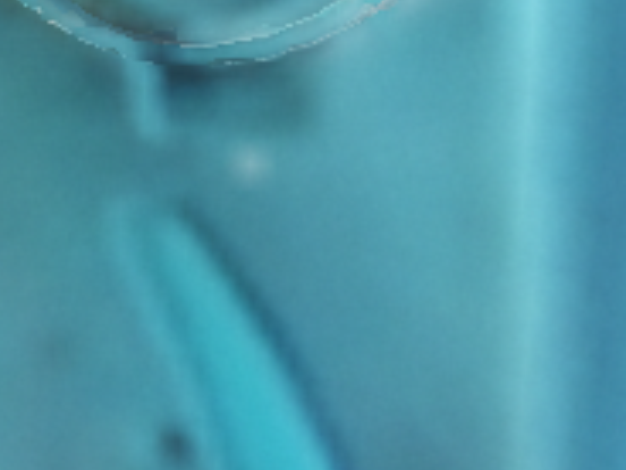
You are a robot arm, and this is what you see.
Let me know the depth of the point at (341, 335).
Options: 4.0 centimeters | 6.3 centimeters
6.3 centimeters
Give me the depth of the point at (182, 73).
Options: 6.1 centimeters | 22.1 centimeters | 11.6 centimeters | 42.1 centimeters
6.1 centimeters
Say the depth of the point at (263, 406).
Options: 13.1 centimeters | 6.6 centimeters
6.6 centimeters
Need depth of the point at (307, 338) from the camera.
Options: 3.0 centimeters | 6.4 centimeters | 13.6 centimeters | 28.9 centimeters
6.4 centimeters
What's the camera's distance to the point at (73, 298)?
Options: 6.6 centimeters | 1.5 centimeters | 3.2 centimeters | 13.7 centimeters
6.6 centimeters
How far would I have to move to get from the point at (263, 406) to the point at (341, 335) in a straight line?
0.7 centimeters.
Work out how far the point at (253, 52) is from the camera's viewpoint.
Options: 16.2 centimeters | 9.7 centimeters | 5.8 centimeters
5.8 centimeters
